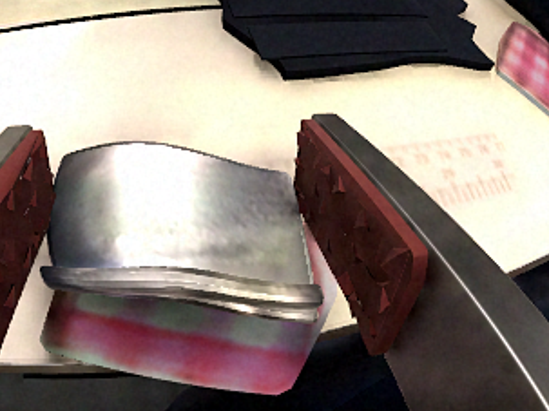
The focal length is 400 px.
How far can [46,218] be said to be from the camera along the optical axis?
61mm

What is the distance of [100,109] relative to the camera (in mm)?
108

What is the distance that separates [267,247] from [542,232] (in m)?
0.108

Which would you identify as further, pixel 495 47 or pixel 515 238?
pixel 495 47

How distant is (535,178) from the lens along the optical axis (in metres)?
0.131

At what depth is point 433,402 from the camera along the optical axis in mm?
38

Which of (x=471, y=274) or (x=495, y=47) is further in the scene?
(x=495, y=47)

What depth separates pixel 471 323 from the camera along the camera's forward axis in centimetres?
3.3

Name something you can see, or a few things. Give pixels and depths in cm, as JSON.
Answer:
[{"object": "dark fabric strip", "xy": [343, 38], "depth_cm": 13.1}, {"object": "shiny metal clip", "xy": [140, 245], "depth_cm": 6.5}]

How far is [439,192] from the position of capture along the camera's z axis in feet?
0.386

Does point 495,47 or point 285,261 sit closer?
point 285,261

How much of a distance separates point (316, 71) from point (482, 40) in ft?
0.340

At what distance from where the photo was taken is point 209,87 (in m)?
0.119

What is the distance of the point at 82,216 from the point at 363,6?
0.134 metres

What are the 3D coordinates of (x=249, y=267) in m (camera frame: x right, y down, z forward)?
(-0.004, 0.010, 0.068)

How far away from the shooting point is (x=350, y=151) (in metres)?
0.059

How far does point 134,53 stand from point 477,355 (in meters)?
0.127

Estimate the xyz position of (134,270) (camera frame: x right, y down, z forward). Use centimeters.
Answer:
(-2.2, 1.1, 6.0)
